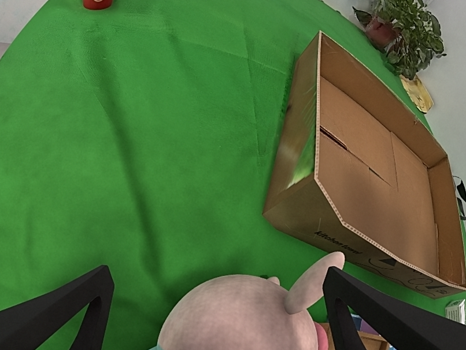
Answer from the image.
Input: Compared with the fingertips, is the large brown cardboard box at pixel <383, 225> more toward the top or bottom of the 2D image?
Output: Top
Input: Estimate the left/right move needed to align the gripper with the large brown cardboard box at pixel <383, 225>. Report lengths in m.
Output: Right 0.25 meters
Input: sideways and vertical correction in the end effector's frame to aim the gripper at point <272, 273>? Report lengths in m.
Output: Right 0.05 meters; down 0.09 meters
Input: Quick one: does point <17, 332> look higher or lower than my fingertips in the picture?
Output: Lower
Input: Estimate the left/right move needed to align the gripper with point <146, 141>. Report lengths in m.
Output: Left 0.07 meters
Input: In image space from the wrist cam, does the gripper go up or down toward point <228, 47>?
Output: Up
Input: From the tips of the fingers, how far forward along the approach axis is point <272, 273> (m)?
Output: 0.10 meters
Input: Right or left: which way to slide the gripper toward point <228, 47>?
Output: Right
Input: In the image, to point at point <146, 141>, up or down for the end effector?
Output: Up
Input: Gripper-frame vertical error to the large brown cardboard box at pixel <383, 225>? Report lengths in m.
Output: Down 0.11 meters
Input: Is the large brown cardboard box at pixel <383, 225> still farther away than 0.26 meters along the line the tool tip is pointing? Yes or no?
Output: No
